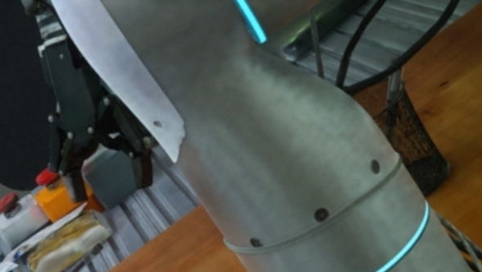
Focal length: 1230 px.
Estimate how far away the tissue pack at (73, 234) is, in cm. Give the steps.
True span ≈ 13.5 cm
Endpoints: (27, 267), (101, 214)
Apparent span = √((101 − 27)² + (267 − 214)²) = 91 px
Distance = focal length × true span / apparent span = 1230 × 13.5 / 91 = 182.5 cm
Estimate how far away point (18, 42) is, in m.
2.67
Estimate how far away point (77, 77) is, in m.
1.35
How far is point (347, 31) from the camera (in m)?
1.76
